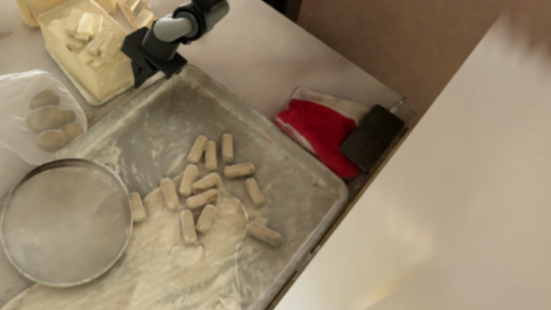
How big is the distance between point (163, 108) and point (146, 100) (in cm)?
3.6

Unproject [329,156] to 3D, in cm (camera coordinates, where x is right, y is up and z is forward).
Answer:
(10.0, -0.3, 85.1)

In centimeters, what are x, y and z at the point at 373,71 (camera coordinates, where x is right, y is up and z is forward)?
(37.0, 31.7, 173.4)

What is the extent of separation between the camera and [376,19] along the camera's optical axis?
5.115 ft

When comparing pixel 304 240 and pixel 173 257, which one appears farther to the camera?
pixel 304 240

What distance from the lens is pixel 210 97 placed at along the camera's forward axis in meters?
0.906

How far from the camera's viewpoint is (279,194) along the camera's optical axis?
32.52 inches

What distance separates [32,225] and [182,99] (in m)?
0.348

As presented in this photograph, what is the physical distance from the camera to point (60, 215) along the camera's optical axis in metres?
0.732

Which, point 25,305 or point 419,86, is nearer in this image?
point 25,305

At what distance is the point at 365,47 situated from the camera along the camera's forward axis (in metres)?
1.678

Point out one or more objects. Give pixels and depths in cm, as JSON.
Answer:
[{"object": "black phone", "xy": [378, 122], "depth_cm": 91.7}, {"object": "round metal sieve", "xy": [74, 232], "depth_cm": 73.0}, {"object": "dough roll", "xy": [174, 203], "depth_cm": 76.8}, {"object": "clear plastic bag", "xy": [35, 116], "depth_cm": 74.7}]

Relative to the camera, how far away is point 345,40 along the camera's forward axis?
5.627 feet

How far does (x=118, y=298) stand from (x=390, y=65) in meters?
1.285

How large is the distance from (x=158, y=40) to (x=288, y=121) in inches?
10.66

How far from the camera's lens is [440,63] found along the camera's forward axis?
1.518 metres

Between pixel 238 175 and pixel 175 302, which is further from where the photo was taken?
pixel 238 175

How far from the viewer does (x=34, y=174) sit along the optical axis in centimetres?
72.8
